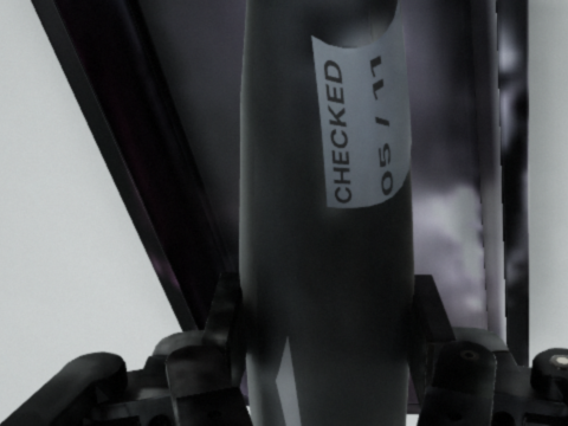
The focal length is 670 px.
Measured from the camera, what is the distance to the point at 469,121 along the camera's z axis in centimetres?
19.3

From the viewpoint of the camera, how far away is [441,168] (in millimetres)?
206

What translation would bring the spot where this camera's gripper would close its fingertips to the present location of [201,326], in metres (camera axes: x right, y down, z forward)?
(-0.042, 0.015, 0.052)

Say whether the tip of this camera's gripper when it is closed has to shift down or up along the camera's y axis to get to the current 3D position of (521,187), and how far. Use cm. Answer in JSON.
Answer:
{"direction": "up", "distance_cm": 3.2}

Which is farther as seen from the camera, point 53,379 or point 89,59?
point 89,59

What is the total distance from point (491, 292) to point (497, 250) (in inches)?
1.13

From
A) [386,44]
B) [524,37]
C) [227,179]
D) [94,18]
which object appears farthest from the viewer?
[227,179]

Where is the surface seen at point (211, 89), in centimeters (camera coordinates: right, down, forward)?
(-2.2, -3.8, 20.6)

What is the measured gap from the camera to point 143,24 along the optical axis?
0.643 feet

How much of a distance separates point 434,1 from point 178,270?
11.9 cm

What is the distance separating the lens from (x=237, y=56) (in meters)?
0.197

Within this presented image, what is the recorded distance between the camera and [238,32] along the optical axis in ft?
0.629

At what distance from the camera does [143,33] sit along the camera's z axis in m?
0.197

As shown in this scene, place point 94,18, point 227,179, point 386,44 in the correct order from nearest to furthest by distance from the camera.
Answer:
point 386,44 < point 94,18 < point 227,179

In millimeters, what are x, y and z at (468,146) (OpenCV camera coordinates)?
(55, -20, 199)

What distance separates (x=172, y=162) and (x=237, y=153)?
2.1 centimetres

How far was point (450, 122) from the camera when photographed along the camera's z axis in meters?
0.195

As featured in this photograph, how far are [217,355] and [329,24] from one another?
0.240ft

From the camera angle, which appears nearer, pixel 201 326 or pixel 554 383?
pixel 554 383

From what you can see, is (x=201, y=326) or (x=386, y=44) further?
(x=201, y=326)

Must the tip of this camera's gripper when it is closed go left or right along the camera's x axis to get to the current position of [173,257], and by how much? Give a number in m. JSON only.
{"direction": "left", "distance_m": 0.049}

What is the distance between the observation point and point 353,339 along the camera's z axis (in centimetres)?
16.5

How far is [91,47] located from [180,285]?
0.085 m

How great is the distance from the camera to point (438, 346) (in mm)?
150

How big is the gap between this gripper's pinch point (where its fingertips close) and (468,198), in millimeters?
59

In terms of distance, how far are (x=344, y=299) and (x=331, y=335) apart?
11 millimetres

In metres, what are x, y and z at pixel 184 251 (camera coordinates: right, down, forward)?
(-0.034, 0.013, 0.228)
